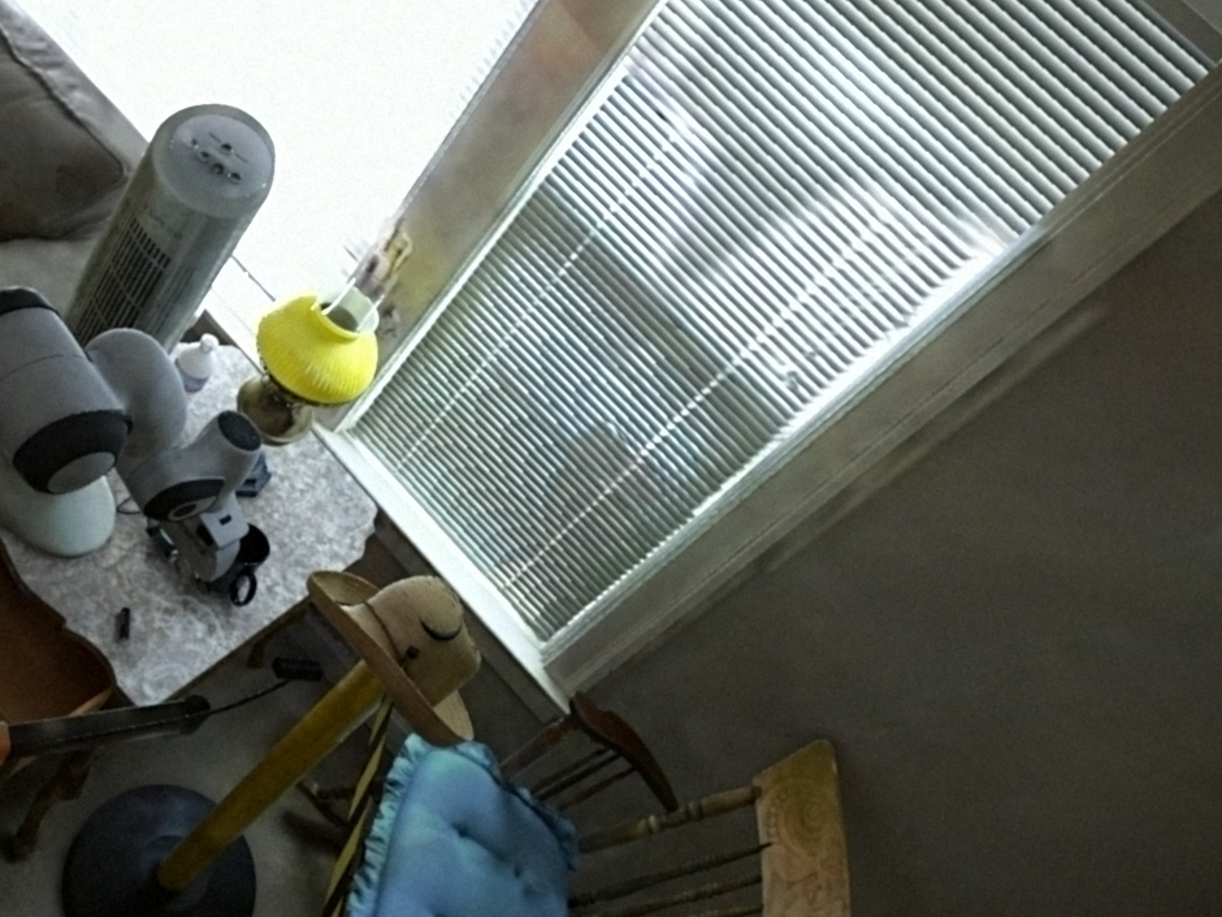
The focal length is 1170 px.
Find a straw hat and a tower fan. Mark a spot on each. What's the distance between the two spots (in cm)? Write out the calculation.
Straw hat: at (377, 631), depth ~ 146.6 cm
Tower fan: at (177, 267), depth ~ 141.2 cm
Gap across the image ~ 51.0 cm
Depth gap = 146.6 - 141.2 = 5.4 cm
Distance = sqrt(gap across the image**2 + depth gap**2) = sqrt(51.0**2 + 5.4**2) = 51.3 cm
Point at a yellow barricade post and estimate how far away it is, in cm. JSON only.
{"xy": [154, 864], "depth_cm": 206.2}
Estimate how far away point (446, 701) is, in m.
1.644
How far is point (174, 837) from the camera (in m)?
2.111
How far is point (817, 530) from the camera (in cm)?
184.3
